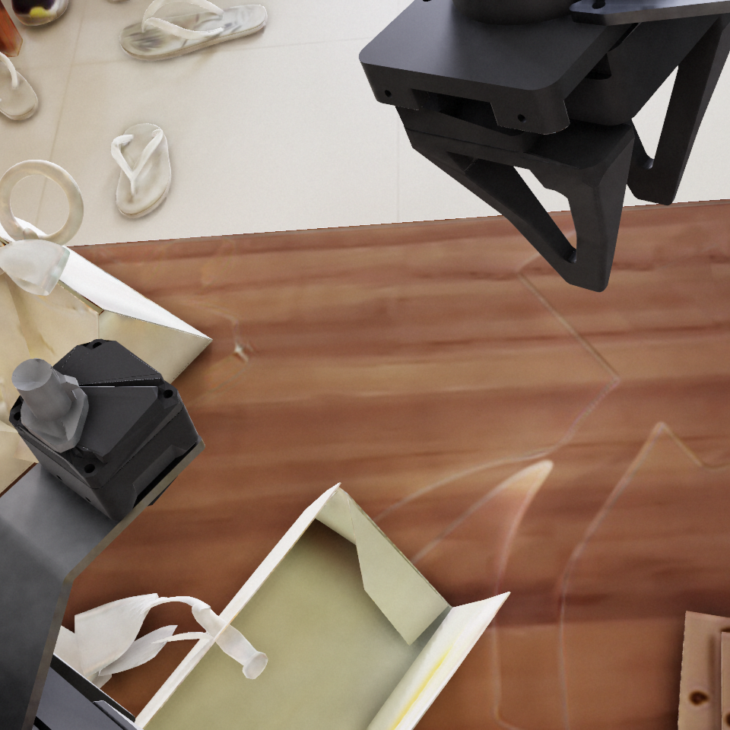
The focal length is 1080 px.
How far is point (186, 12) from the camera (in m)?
1.984
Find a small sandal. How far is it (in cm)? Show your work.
Pixel: (150, 144)
Edge pixels: (120, 172), (170, 167)
Apparent size = sqrt((170 - 120)^2 + (172 - 167)^2) = 50 px
Physical size: about 8.3 cm
Distance = focal length * physical size / apparent size = 1080 * 8.3 / 50 = 179.3 cm
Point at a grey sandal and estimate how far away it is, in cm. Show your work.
Pixel: (134, 36)
Edge pixels: (121, 30), (259, 30)
Apparent size = 259 - 121 = 138 px
Physical size: about 25.4 cm
Distance = focal length * physical size / apparent size = 1080 * 25.4 / 138 = 198.8 cm
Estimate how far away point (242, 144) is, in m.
1.795
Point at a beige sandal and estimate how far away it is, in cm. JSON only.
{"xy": [20, 96], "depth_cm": 188.3}
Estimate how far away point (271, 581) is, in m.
0.431
